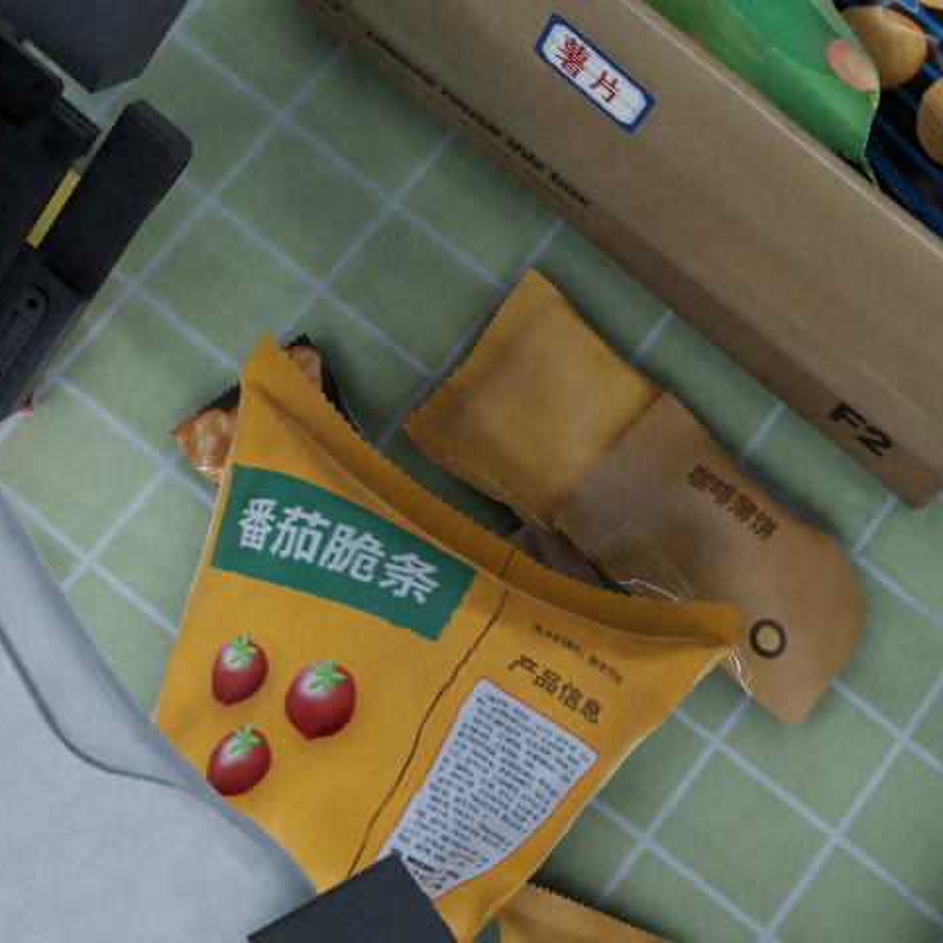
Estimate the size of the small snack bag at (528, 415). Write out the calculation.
Physical size ≈ 6.5 cm
Endpoints: (472, 486), (596, 332)
Apparent size = √((596 - 472)² + (486 - 332)²) = 198 px
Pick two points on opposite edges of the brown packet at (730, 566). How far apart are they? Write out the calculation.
Physical size ≈ 10.0 cm
Endpoints: (607, 455), (840, 667)
Apparent size = √((840 - 607)² + (667 - 455)²) = 315 px
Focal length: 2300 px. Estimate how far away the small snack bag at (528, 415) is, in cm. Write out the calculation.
Distance from the camera = focal length · physical size / apparent size = 2300 · 6.5 / 198 = 75.5 cm
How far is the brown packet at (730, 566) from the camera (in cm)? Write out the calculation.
Distance from the camera = focal length · physical size / apparent size = 2300 · 10.0 / 315 = 73.0 cm
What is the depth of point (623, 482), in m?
0.741
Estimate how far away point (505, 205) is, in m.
0.772
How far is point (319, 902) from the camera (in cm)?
33.6
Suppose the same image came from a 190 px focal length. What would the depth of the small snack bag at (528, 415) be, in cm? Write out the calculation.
Distance from the camera = focal length · physical size / apparent size = 190 · 6.5 / 198 = 6.2 cm
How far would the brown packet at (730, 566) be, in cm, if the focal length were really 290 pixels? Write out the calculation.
Distance from the camera = focal length · physical size / apparent size = 290 · 10.0 / 315 = 9.2 cm
